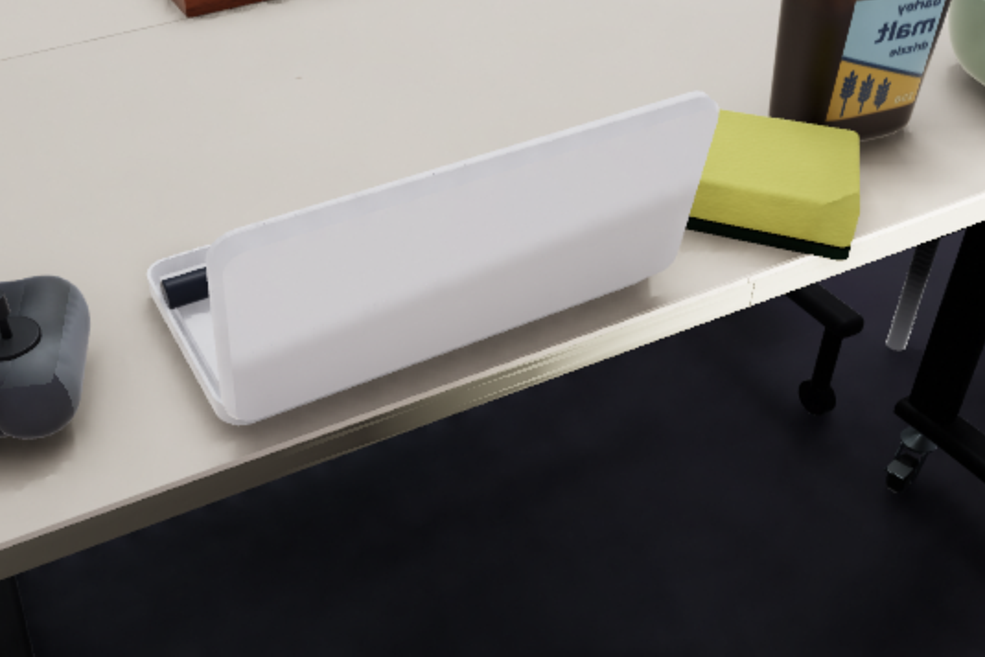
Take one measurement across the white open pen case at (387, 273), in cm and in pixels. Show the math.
True size: about 22.0 cm
Endpoints: (180, 349), (706, 157)
Size in pixels = sqrt((706 - 180)^2 + (349 - 157)^2) = 560 px
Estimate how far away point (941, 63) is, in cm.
62.7
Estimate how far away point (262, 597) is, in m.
1.281
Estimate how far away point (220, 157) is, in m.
0.580
